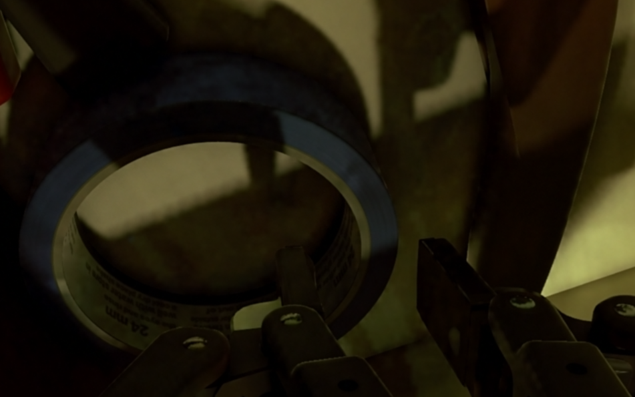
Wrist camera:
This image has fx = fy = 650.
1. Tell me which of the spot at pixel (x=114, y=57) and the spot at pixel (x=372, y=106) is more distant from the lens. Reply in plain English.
The farther one is the spot at pixel (x=372, y=106).
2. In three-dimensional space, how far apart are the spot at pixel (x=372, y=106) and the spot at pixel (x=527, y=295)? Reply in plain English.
6.7 centimetres
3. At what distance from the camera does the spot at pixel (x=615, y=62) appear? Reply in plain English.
The spot at pixel (x=615, y=62) sits about 17.8 centimetres away.
